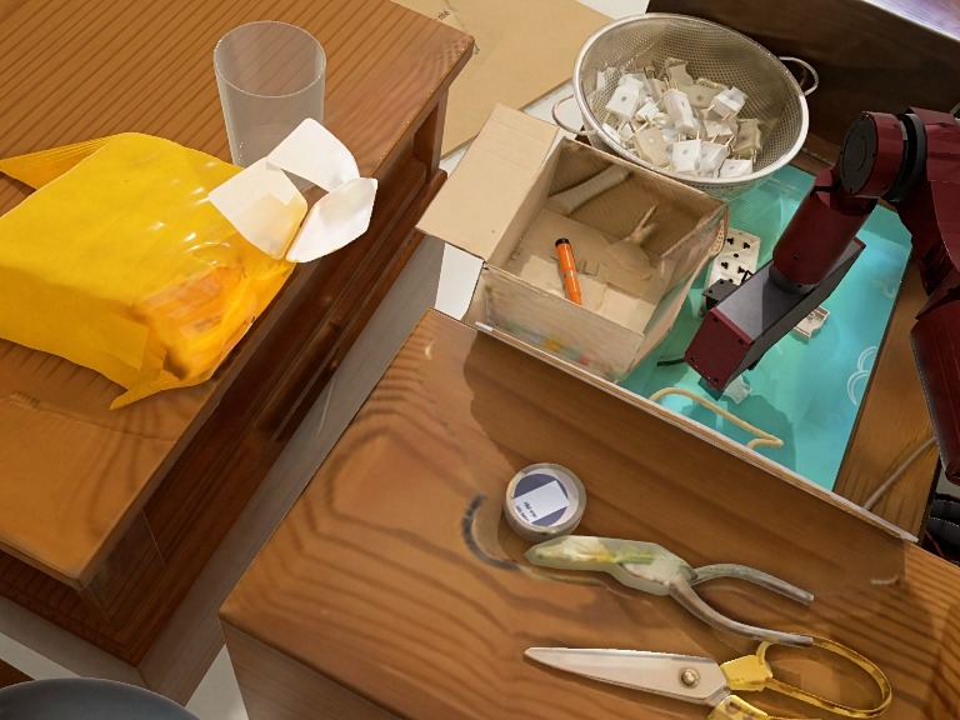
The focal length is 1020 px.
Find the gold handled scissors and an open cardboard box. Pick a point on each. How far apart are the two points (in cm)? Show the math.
Gold handled scissors: at (746, 674), depth ≈ 63.8 cm
Open cardboard box: at (616, 254), depth ≈ 102.2 cm
Offset across the image ≈ 30.5 cm
Depth offset = 102.2 − 63.8 = 38.4 cm
Straight-line distance = √(offset across the image² + depth offset²) = √(30.5² + 38.4²) = 49.0 cm
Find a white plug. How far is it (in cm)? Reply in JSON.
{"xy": [684, 159], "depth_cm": 103.9}
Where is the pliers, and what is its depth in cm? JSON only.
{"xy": [646, 570], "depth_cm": 66.0}
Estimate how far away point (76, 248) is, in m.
0.672
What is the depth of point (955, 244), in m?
0.646
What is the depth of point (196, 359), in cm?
67.0
